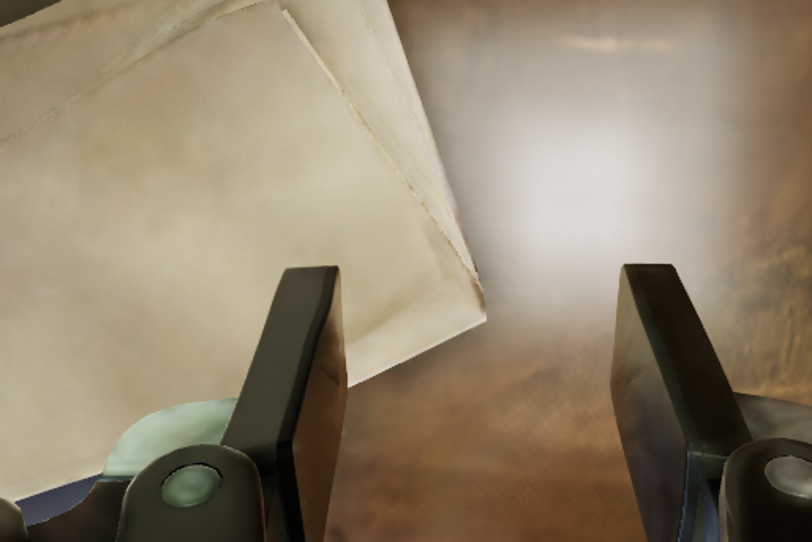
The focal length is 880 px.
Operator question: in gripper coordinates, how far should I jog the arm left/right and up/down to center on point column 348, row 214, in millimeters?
29 millimeters left, then 25 millimeters down.
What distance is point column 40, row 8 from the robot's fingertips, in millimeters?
Approximately 139 millimeters.
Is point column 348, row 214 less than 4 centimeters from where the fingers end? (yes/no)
No
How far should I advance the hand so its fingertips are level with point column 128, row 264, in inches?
3.6 inches forward.
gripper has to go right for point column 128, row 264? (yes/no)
No
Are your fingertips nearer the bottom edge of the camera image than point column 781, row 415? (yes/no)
No.
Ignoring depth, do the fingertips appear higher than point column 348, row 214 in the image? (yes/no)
No.
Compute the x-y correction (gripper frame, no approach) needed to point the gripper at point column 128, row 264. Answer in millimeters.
85 millimeters left, then 40 millimeters down.
